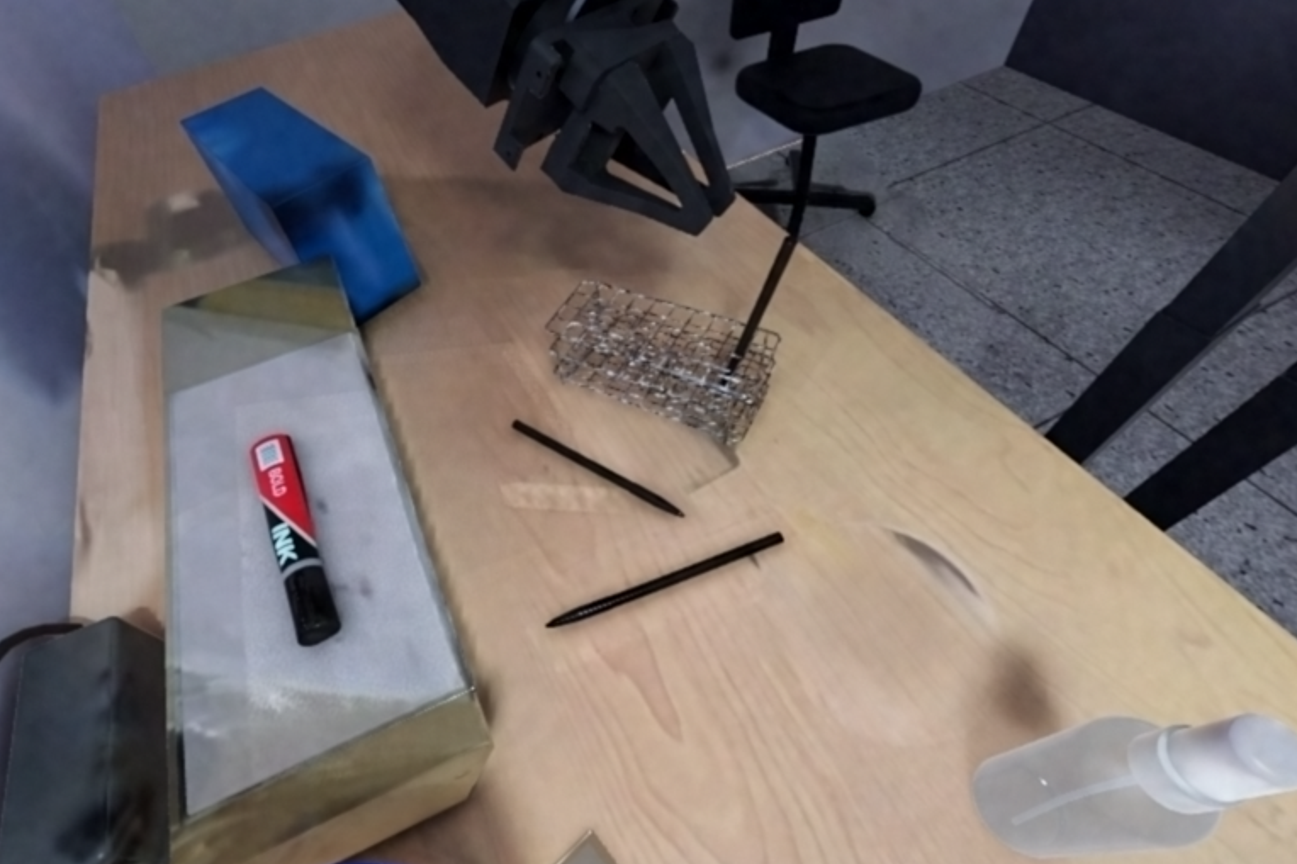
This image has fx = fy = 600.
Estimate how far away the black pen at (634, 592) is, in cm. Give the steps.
Real span ≈ 15.6 cm
Opposite edges: (545, 626), (784, 536)
Span in pixels = sqrt((784 - 545)^2 + (626 - 536)^2) = 255 px
Depth = focal length * real span / span in pixels = 600 * 15.6 / 255 = 36.7 cm
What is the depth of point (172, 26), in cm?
136.6
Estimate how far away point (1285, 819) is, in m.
0.271
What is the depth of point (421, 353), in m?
0.509
